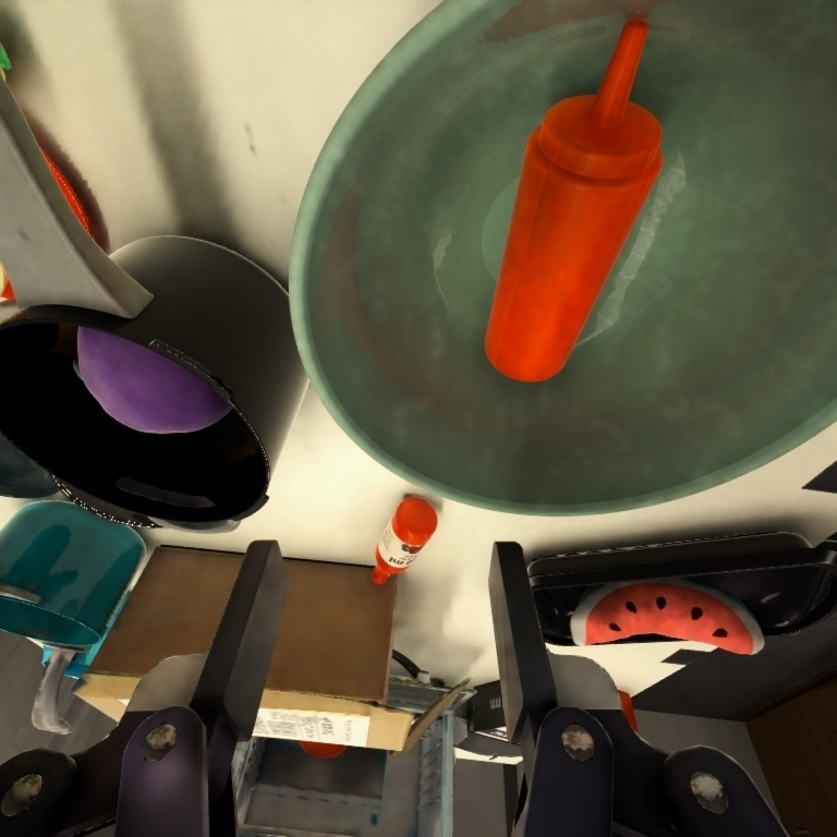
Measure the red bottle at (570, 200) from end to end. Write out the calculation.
Actual span ≈ 10.1 cm
Edges: (491, 363), (637, 67)
Span in pixels = √((637 − 491)² + (363 − 67)²) = 330 px
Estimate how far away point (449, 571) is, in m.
0.41
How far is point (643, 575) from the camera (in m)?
0.33
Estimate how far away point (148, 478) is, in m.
0.23
